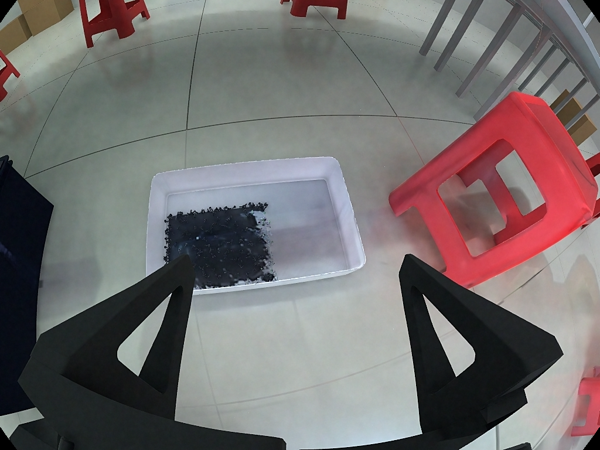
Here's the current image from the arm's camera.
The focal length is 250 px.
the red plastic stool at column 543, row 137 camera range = 11 inches.
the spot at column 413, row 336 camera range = 4 inches.
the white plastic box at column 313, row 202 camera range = 27 inches.
